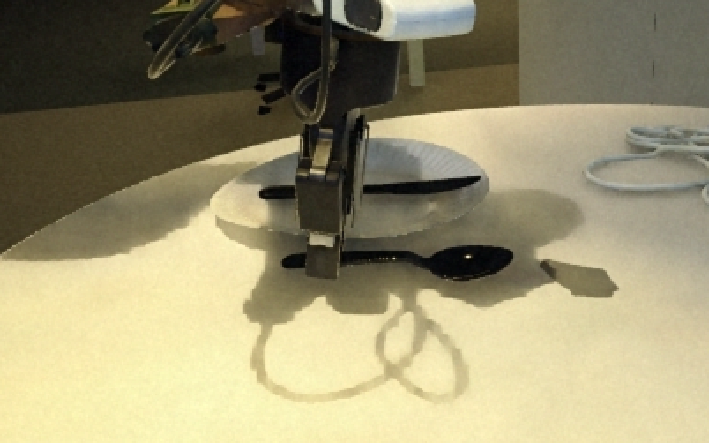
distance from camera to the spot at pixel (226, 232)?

Roughly 35.4 inches from the viewpoint.

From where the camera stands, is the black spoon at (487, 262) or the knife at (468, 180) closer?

Pretty sure it's the black spoon.

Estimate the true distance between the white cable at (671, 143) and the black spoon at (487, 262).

About 12.6 inches apart.

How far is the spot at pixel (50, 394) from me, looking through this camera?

Around 26.9 inches.

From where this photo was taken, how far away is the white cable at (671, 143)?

39.7 inches or so.

